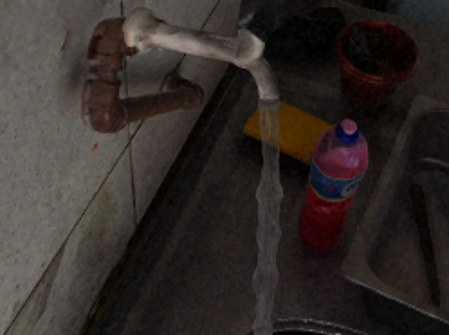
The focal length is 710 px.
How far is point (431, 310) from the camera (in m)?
0.774
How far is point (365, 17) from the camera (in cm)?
124.9
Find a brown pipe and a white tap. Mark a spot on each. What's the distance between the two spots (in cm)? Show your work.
Brown pipe: at (103, 110), depth ≈ 52.3 cm
White tap: at (249, 42), depth ≈ 48.5 cm
Difference in the image plane ≈ 11.6 cm
Depth difference = 52.3 - 48.5 = 3.8 cm
Total distance = √(difference in the image plane² + depth difference²) = √(11.6² + 3.8²) = 12.2 cm
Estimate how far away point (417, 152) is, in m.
1.027
